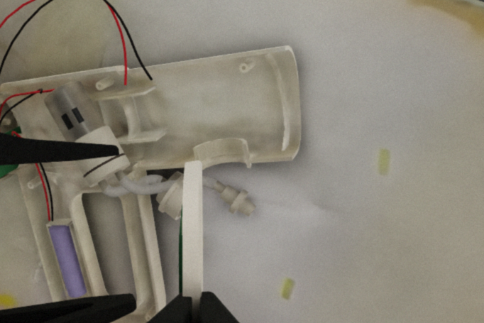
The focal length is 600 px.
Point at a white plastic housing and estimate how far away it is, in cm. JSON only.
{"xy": [256, 121], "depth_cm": 33.9}
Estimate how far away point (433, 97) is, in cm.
30.1
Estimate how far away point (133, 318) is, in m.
0.413
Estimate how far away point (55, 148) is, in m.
0.199
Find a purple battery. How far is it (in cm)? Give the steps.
Pixel: (70, 262)
Edges: (58, 225), (78, 297)
Size in pixels = sqrt((78 - 58)^2 + (297 - 225)^2) = 75 px
Physical size ≈ 5.3 cm
Distance from the camera = focal length * physical size / size in pixels = 600 * 5.3 / 75 = 42.4 cm
